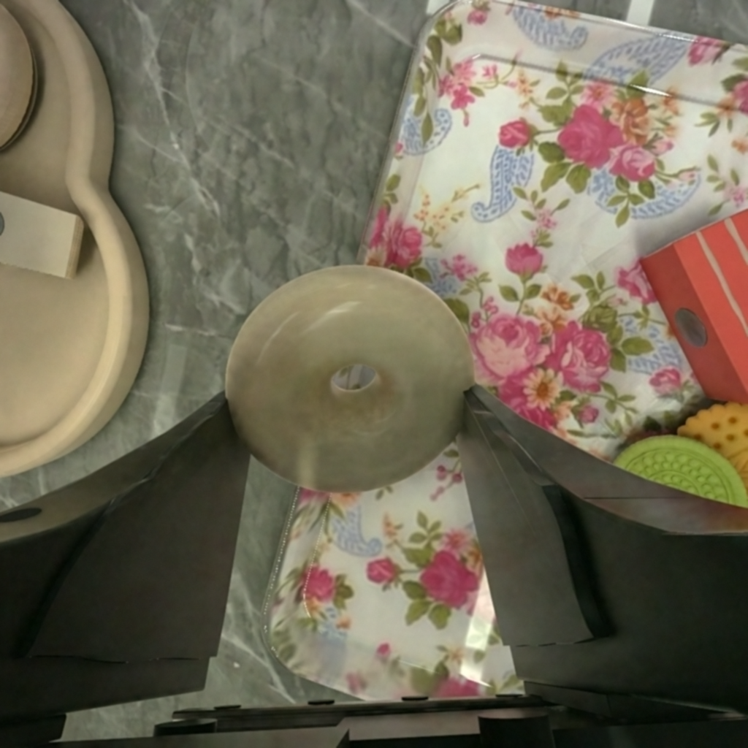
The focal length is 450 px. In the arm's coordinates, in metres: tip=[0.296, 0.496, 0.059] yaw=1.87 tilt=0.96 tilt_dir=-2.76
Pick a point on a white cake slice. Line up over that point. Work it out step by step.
White cake slice: pixel (30, 236)
Where the gripper would land: (375, 364)
Offset right in the picture ≈ -0.135 m
Offset up in the picture ≈ 0.060 m
Picture right, in the arm's axes = (cos(yaw), sin(yaw)) = (cos(1.87), sin(1.87)) = (-0.295, 0.956)
Picture up, in the arm's axes = (-sin(yaw), cos(yaw)) = (-0.956, -0.295)
Move = offset right * picture right + offset up * picture up = -0.135 * (-0.295, 0.956) + 0.060 * (-0.956, -0.295) = (-0.018, -0.147) m
Target = tip + move = (0.296, 0.496) + (-0.018, -0.147) = (0.278, 0.349) m
Distance to move = sqrt((-0.018)^2 + (-0.147)^2) = 0.148 m
Lined up to begin with (within 0.02 m)? 0.148 >= 0.02, so no
